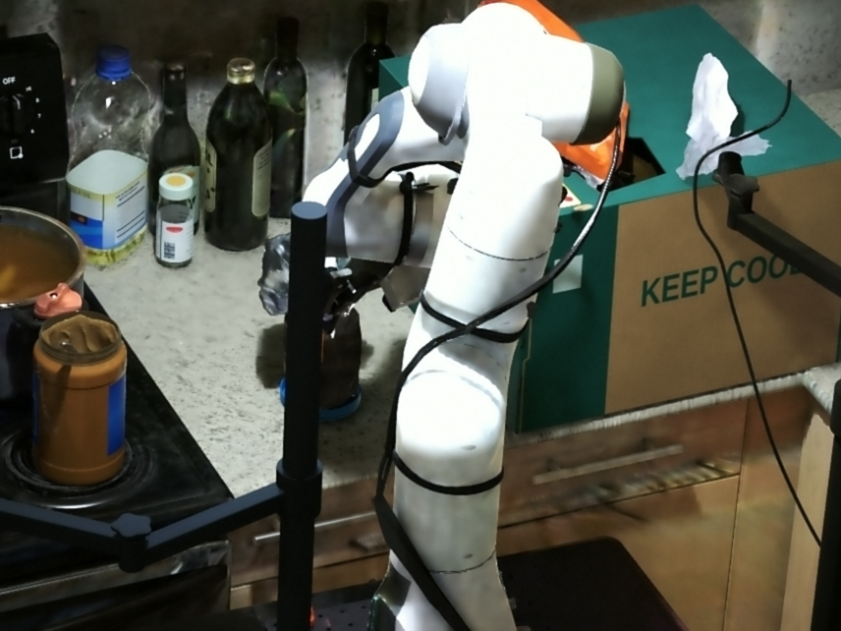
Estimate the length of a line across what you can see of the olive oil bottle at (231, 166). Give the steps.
Actual span: about 8.2 cm
Edges: (205, 166), (271, 168)
Span in pixels = sqrt((271 - 205)^2 + (168 - 166)^2) = 66 px
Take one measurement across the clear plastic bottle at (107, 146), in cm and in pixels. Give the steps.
Actual span: about 28.1 cm
Edges: (104, 265), (110, 45)
Span in pixels = sqrt((110 - 104)^2 + (265 - 45)^2) = 220 px
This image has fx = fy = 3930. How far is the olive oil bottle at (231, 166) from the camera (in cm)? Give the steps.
Depth = focal length * actual span / span in pixels = 3930 * 8.2 / 66 = 488.3 cm
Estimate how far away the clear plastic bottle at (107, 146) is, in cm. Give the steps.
Depth = focal length * actual span / span in pixels = 3930 * 28.1 / 220 = 502.0 cm
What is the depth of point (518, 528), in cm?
476.0
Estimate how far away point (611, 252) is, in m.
4.572
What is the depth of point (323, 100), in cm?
504.8
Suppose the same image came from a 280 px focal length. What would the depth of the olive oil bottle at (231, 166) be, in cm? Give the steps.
Depth = focal length * actual span / span in pixels = 280 * 8.2 / 66 = 34.8 cm
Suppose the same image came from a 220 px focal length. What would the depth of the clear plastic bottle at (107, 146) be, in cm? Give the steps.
Depth = focal length * actual span / span in pixels = 220 * 28.1 / 220 = 28.1 cm
